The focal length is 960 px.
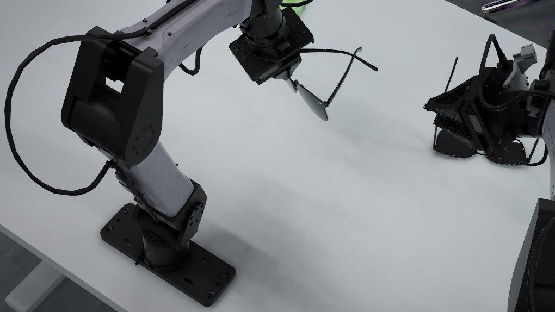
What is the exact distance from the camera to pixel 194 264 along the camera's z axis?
4.420ft

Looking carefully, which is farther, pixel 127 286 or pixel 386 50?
pixel 386 50

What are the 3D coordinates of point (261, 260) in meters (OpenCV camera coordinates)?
(-0.022, 0.149, 1.368)

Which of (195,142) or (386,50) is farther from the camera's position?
(386,50)

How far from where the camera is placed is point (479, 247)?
4.572 feet

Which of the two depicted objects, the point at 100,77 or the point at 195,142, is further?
the point at 195,142

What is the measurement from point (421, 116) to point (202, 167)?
36.4cm

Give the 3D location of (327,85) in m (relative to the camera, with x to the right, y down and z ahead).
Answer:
(0.083, -0.117, 1.574)

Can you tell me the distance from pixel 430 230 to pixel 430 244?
0.03 meters

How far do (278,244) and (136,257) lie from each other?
0.20 metres

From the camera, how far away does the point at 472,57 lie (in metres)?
1.62

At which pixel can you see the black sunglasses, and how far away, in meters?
(315, 102), 1.312 meters

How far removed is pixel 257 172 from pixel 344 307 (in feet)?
0.86

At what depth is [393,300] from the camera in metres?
1.34

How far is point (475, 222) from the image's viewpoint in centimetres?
142.0

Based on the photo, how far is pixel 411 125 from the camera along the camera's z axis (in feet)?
5.01

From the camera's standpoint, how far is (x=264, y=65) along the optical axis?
1283mm

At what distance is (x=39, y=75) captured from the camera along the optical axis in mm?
1564
